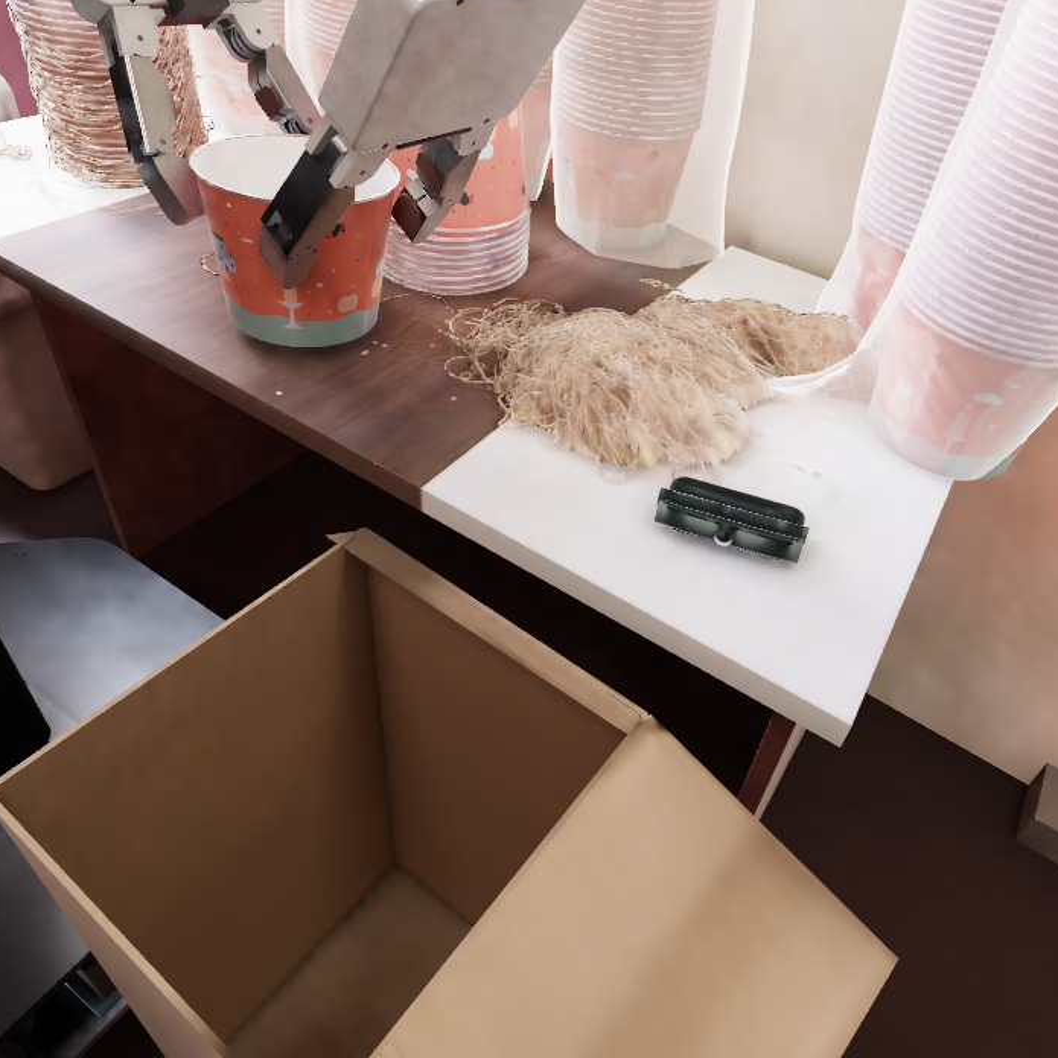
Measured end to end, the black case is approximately 11.1 centimetres.
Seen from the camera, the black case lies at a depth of 62.2 centimetres.
